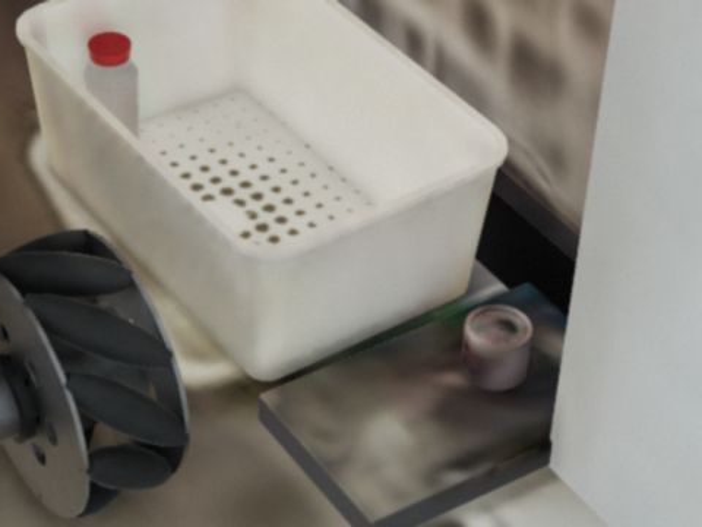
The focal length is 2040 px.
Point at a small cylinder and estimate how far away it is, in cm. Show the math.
Pixel: (493, 325)
Edge pixels: (491, 390), (500, 304)
Apparent size = √((500 − 491)² + (390 − 304)²) = 86 px
Real size ≈ 6.2 cm
Distance from the camera = focal length × real size ÷ apparent size = 2040 × 6.2 ÷ 86 = 147.1 cm
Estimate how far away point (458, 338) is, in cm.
149.3
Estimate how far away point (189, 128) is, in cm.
172.8
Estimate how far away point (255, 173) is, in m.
1.680
